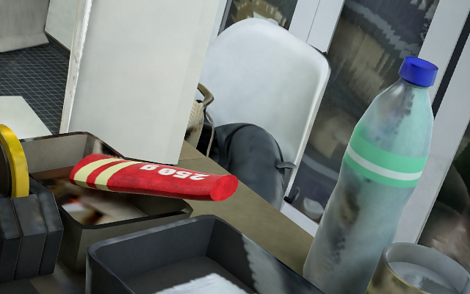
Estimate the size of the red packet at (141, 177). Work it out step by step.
True size ≈ 15.4 cm
Endpoints: (74, 167), (233, 193)
Apparent size = √((233 − 74)² + (193 − 167)²) = 161 px
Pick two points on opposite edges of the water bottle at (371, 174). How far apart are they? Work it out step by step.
True size ≈ 6.5 cm
Endpoints: (341, 163), (413, 191)
Apparent size = √((413 − 341)² + (191 − 163)²) = 77 px
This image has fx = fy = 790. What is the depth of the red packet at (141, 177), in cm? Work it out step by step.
Distance = focal length × true size / apparent size = 790 × 15.4 / 161 = 75.6 cm
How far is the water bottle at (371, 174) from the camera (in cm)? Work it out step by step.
Distance = focal length × true size / apparent size = 790 × 6.5 / 77 = 66.7 cm
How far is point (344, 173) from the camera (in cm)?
68.7
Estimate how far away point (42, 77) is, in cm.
100.2
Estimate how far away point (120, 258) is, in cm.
63.2
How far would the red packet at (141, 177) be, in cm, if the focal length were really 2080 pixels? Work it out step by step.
Distance = focal length × true size / apparent size = 2080 × 15.4 / 161 = 199.0 cm
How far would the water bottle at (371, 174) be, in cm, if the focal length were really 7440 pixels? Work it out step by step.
Distance = focal length × true size / apparent size = 7440 × 6.5 / 77 = 628.1 cm
